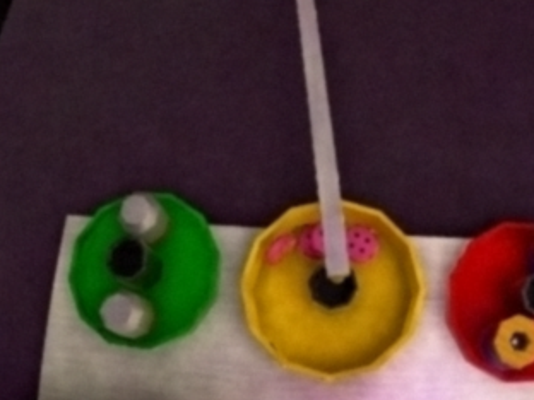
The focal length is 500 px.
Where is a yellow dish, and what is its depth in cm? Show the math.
Pixel: (310, 317)
Opposite edges: (268, 225), (395, 351)
Size in the image = √((395 − 268)² + (351 − 225)²) = 179 px
Actual size ≈ 7.4 cm
Distance from the camera = focal length × actual size ÷ size in the image = 500 × 7.4 ÷ 179 = 20.7 cm
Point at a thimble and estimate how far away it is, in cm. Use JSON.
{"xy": [122, 305], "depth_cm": 19.6}
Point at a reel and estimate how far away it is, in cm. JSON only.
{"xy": [526, 351], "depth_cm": 18.3}
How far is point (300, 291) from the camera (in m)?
0.22
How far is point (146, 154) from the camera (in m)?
0.26
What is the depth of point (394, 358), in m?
0.21
